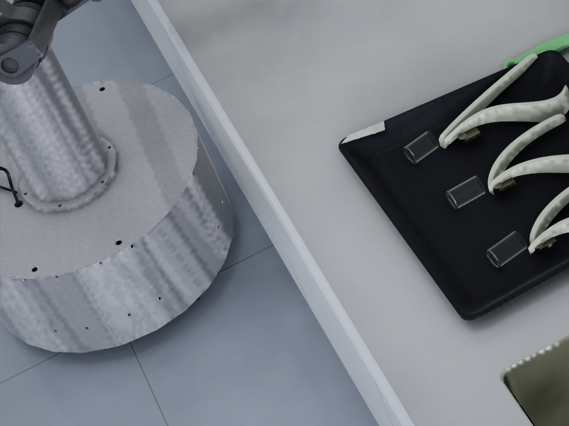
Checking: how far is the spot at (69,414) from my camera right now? The spot at (69,414) sits about 3.13m away.
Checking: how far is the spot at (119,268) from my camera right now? The spot at (119,268) sits about 3.01m away.
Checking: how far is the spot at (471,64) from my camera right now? The spot at (471,64) sits about 2.24m away.
